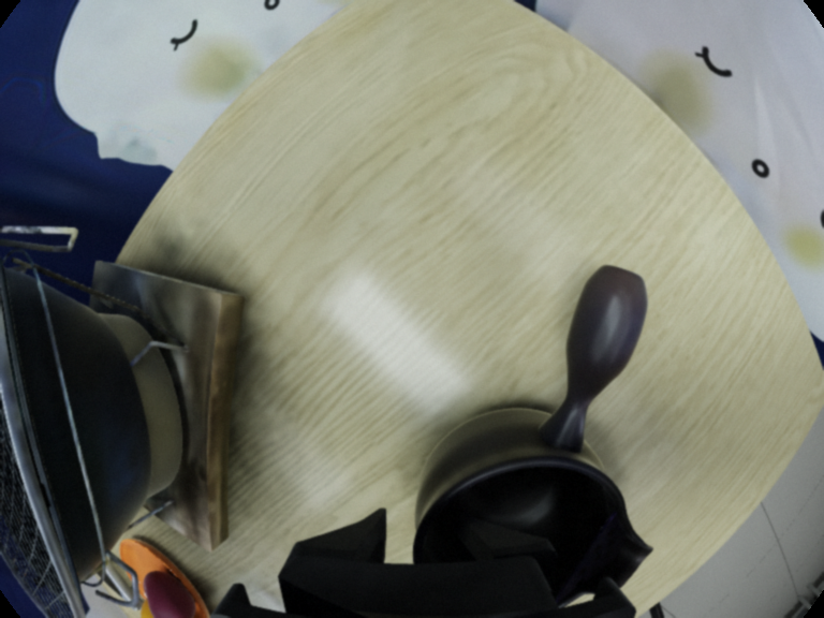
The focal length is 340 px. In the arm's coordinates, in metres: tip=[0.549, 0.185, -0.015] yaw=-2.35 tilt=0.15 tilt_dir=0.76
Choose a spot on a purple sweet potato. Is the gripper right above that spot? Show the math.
Purple sweet potato: at (166, 600)
Spot straight below the gripper: (422, 505)
Gap right in the image: about -0.243 m
Gap up in the image: about -0.175 m
Image right, in the arm's axes = (cos(yaw), sin(yaw)) = (cos(-2.35), sin(-2.35)) = (-0.703, -0.711)
Image up, in the arm's axes = (-sin(yaw), cos(yaw)) = (0.711, -0.703)
Move = gap right * image right + gap up * image up = -0.243 * (-0.703, -0.711) + (-0.175) * (0.711, -0.703) = (0.046, 0.296) m
New position = tip + move = (0.549, 0.185) + (0.046, 0.296) = (0.595, 0.481) m
Length of the move = sqrt(0.046^2 + 0.296^2) = 0.300 m
Lined up (within 0.02 m)? 0.300 >= 0.02, so no
